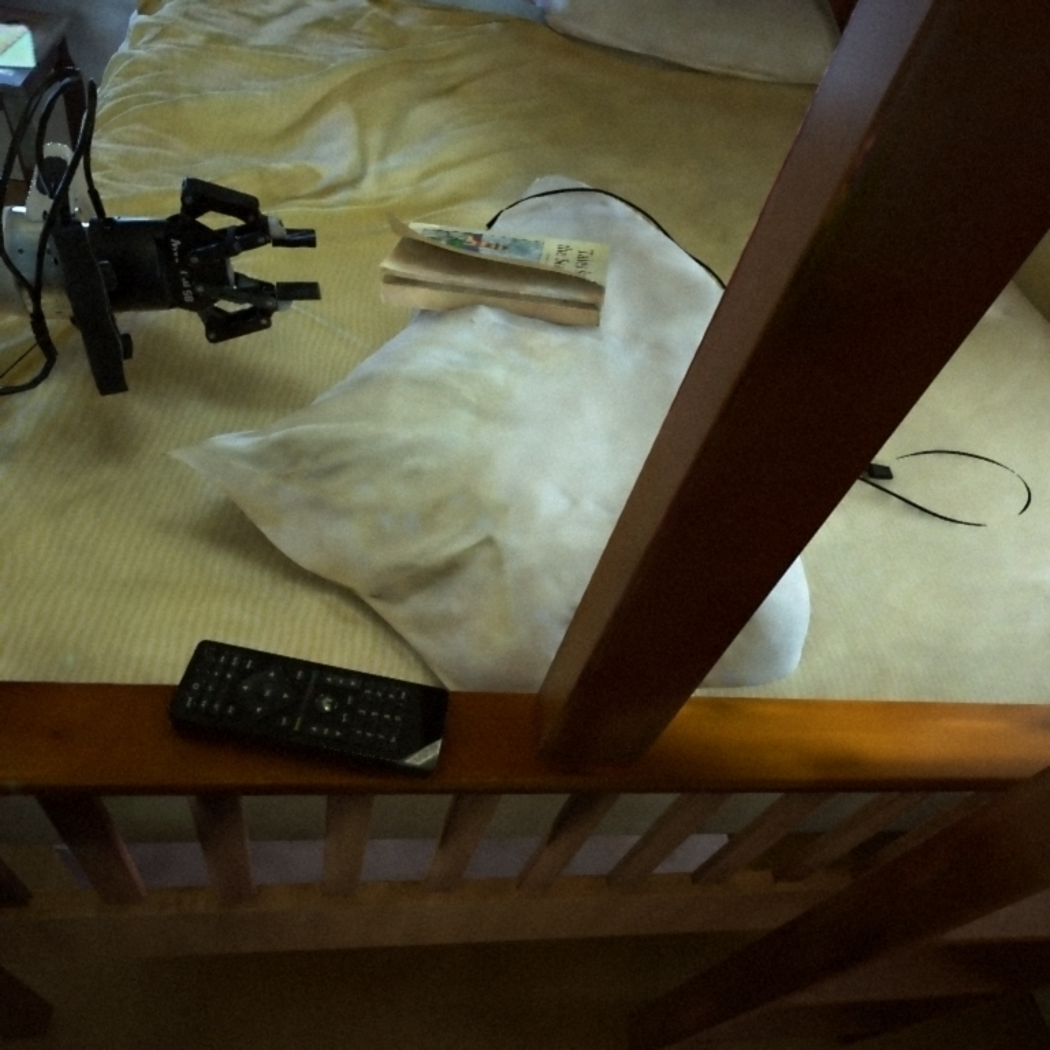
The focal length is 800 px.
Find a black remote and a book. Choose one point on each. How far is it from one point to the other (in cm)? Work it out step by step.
Black remote: pixel (390, 722), depth ~ 48.2 cm
Book: pixel (576, 280), depth ~ 72.3 cm
Offset in the image plane ~ 36.5 cm
Depth offset = 72.3 - 48.2 = 24.1 cm
Distance = sqrt(offset in the image plane**2 + depth offset**2) = sqrt(36.5**2 + 24.1**2) = 43.7 cm
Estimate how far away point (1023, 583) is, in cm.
86.3
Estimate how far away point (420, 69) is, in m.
1.34
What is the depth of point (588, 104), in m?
1.50
